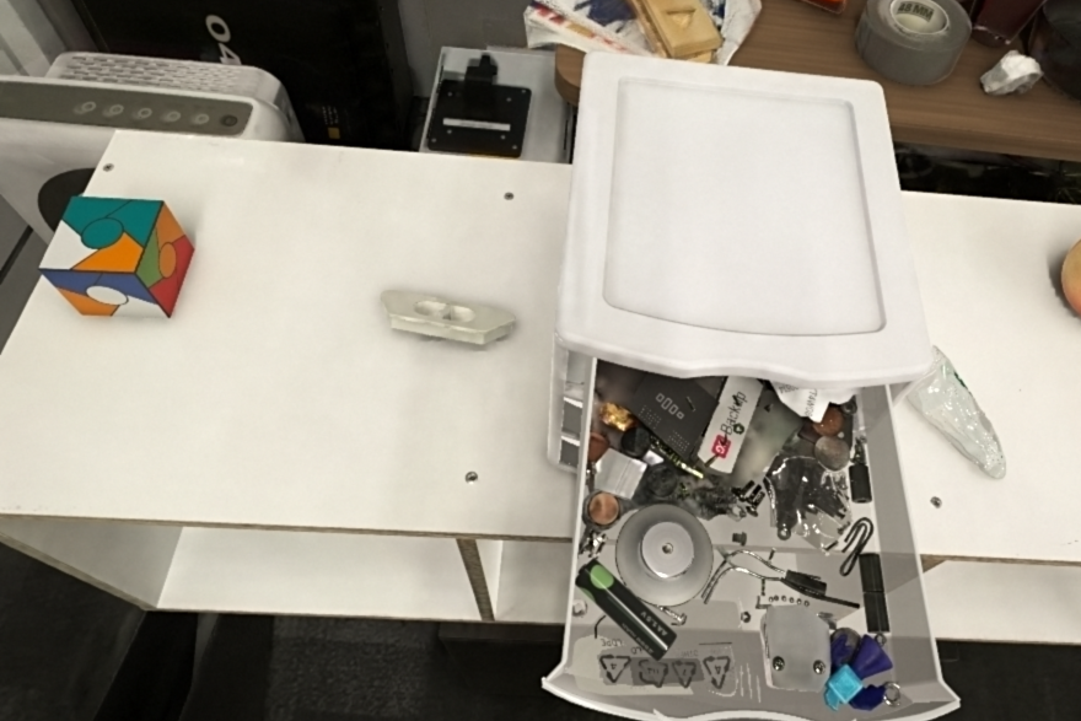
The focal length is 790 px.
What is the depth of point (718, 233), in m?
0.402
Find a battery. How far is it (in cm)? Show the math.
Position in the image: (596, 574)
Opposite edges: (581, 566), (668, 649)
Size in pixels = sqrt((668 - 581)^2 + (649 - 566)^2) = 120 px
Real size ≈ 5.0 cm
Distance from the camera = focal length * real size / size in pixels = 790 * 5.0 / 120 = 32.9 cm
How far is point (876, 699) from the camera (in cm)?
34.1
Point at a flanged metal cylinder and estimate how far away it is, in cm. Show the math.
Position in the image: (678, 558)
Opposite edges: (664, 503), (664, 606)
Size in pixels = 606 - 503 = 103 px
Real size ≈ 4.5 cm
Distance from the camera = focal length * real size / size in pixels = 790 * 4.5 / 103 = 34.5 cm
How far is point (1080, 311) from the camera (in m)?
0.594
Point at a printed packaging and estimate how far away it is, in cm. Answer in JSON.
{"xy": [591, 17], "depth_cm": 84.9}
